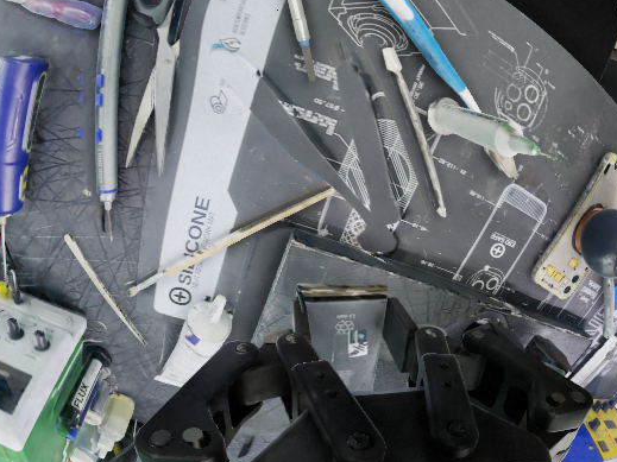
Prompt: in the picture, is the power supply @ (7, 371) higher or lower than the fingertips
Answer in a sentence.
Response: The power supply @ (7, 371) is lower in the picture.

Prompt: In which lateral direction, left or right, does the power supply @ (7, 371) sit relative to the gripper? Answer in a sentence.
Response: With the gripper as reference, the power supply @ (7, 371) sits to the left.

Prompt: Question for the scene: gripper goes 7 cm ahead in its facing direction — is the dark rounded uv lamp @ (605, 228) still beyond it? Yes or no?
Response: no

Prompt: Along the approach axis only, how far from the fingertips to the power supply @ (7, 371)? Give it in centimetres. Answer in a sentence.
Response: Only counting the approach direction, the power supply @ (7, 371) is forward of the fingertip plane by 1.8 cm.

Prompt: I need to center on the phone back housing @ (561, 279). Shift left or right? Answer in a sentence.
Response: For alignment with the phone back housing @ (561, 279), the direction of travel is right.

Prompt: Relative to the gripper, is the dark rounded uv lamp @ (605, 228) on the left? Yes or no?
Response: no

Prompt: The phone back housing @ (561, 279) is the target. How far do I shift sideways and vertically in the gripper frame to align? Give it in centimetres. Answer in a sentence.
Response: Aligning the claw with the phone back housing @ (561, 279) in the tool frame takes 24.3 cm to the right and 1.8 cm down.

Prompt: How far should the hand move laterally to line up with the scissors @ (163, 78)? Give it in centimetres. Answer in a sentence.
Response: In the left-right direction, the scissors @ (163, 78) is displaced from the claw by 10.8 cm to the left.

